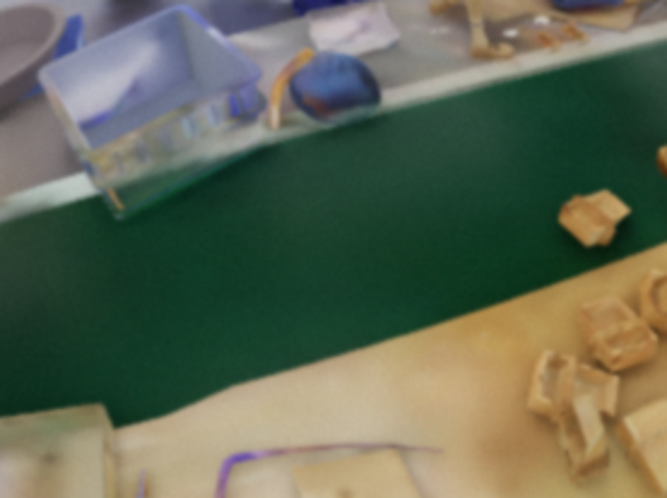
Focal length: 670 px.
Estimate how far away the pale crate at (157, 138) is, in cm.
90.2
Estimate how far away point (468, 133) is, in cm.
95.5
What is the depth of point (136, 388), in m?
0.714
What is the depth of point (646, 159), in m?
0.876
